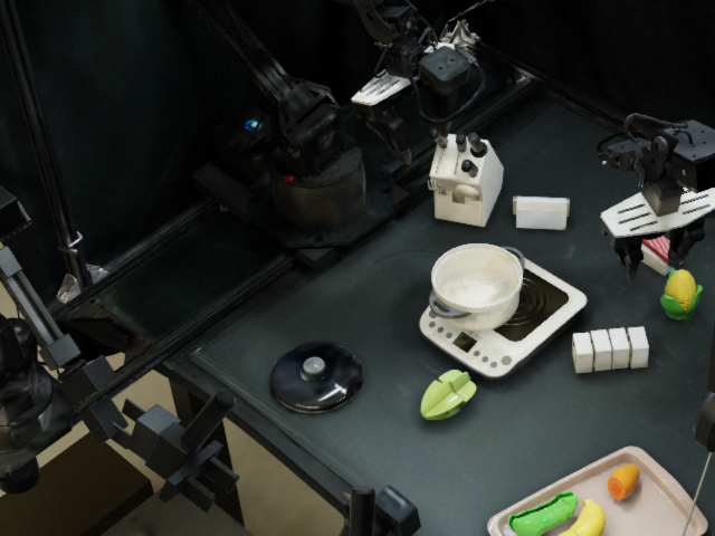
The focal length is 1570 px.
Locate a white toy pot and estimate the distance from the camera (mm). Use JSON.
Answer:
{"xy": [474, 277], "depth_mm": 2075}

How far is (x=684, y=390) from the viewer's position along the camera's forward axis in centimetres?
196.0

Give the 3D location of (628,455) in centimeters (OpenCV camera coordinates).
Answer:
(32.4, 22.4, 188.0)

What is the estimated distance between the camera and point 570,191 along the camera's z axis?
223.8cm

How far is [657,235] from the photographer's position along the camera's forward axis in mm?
1877

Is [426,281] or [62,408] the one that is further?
[426,281]

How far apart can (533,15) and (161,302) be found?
0.71 m

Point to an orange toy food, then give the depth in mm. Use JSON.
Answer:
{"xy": [625, 482], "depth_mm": 1826}

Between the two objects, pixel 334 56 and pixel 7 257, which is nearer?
pixel 7 257

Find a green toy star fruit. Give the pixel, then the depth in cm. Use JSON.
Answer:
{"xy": [459, 380], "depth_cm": 194.1}

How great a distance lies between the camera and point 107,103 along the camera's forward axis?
2.02 meters

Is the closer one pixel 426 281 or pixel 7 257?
pixel 7 257

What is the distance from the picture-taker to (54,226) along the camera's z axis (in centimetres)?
209.1

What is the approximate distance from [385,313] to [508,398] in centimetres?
22.0

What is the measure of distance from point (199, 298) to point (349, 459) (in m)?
0.36

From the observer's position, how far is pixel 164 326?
2.11 metres

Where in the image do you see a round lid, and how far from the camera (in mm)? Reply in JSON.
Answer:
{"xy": [332, 369], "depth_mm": 2009}

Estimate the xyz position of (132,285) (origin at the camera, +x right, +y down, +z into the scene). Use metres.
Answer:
(-0.310, 0.024, 2.170)

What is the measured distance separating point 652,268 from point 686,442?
299mm

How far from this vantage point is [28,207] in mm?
2041

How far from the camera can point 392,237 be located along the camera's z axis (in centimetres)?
219.7
